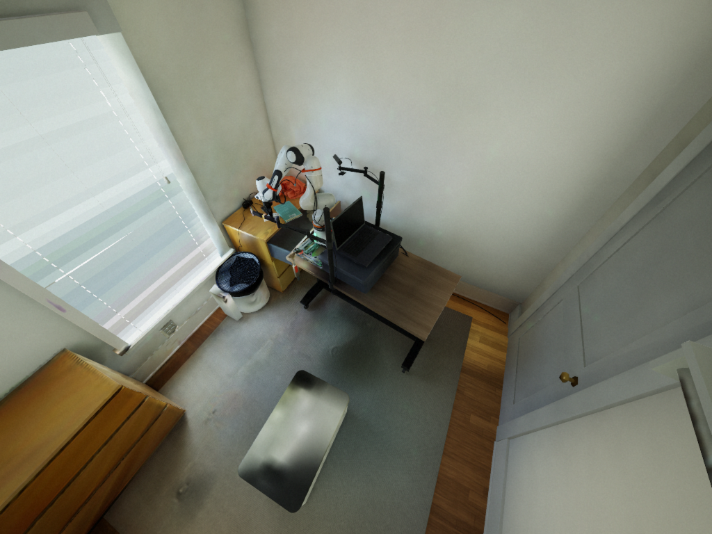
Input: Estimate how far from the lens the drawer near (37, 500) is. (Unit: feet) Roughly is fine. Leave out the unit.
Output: 4
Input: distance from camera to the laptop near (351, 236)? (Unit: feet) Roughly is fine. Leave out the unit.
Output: 6
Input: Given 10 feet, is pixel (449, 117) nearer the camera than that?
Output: yes
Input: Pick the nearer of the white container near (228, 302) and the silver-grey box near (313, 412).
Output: silver-grey box
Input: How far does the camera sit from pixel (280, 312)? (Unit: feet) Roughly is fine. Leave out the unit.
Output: 8
